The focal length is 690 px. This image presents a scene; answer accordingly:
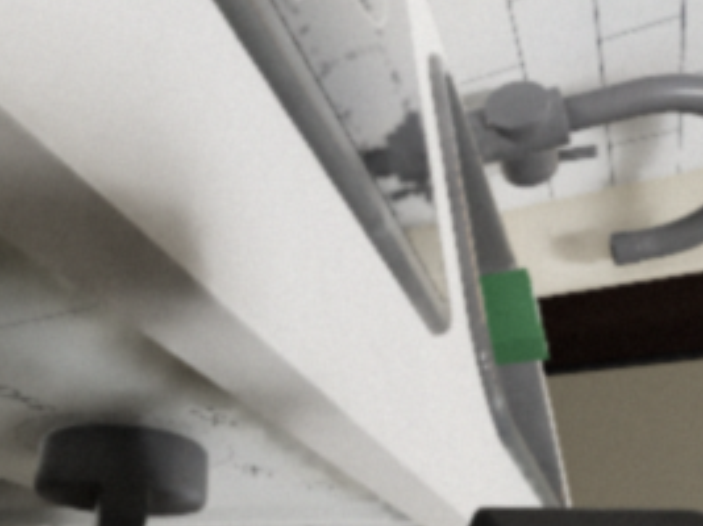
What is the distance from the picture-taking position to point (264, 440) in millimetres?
149

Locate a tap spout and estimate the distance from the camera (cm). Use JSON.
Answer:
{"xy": [646, 93], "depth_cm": 40.7}

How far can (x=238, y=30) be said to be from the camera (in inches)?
3.62

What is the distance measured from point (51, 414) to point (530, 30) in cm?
35.0

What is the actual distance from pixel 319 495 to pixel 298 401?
110 mm

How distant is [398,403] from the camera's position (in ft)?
0.45

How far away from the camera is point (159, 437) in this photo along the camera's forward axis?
0.454ft

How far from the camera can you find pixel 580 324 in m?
1.81

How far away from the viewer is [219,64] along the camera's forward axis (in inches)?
3.34

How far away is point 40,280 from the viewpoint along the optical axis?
82 mm

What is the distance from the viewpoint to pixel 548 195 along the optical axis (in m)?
0.55

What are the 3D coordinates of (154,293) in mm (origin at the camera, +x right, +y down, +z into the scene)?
(-21, 3, 69)

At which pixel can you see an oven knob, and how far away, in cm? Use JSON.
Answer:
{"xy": [132, 456], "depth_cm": 13.3}

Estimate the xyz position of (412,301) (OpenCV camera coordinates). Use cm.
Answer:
(1.1, 0.9, 16.6)
